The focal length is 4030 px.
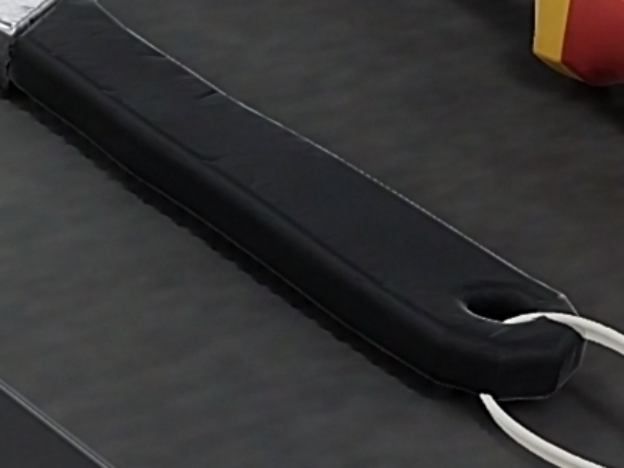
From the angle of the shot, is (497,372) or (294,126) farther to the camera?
(294,126)

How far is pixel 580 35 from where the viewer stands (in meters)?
0.565

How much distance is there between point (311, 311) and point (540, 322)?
0.033m

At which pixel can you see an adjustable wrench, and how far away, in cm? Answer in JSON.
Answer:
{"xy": [394, 261], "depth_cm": 50.9}

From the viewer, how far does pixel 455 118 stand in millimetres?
567

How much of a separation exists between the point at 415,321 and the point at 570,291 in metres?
0.038

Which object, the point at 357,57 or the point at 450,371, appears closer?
the point at 450,371

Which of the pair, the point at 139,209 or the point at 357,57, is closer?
the point at 139,209

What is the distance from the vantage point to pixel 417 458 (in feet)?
1.610

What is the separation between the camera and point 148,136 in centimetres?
53.0

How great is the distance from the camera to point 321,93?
22.35 inches

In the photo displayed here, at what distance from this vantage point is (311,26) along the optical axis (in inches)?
23.03

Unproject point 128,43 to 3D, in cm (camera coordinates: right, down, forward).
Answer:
(-2.5, -2.6, 54.9)

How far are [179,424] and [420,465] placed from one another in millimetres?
30

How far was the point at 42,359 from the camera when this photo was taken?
498 millimetres

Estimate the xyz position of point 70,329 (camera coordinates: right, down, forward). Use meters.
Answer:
(-0.030, 0.012, 0.505)

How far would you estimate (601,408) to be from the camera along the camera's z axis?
50.7 centimetres

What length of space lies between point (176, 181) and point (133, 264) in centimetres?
1.3
